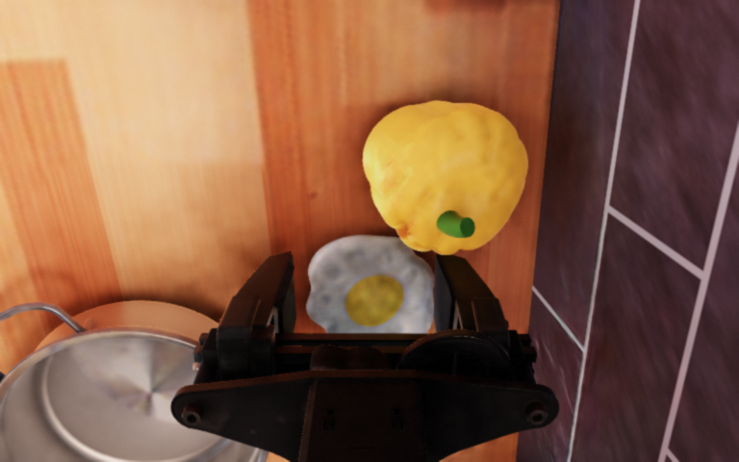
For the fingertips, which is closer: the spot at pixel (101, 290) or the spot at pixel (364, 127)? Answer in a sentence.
Of the two candidates, the spot at pixel (101, 290) and the spot at pixel (364, 127), the one nearest the TCP is the spot at pixel (364, 127).
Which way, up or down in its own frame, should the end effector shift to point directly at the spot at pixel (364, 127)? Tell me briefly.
Move up.
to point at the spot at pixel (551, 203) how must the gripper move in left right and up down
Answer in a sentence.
You point straight at the spot at pixel (551, 203) after moving 72 millimetres right and 21 millimetres up.
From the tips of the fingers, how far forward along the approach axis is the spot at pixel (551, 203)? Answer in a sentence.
Ignoring sideways offset, the spot at pixel (551, 203) is ahead of the fingertips along the approach axis by 25 millimetres.
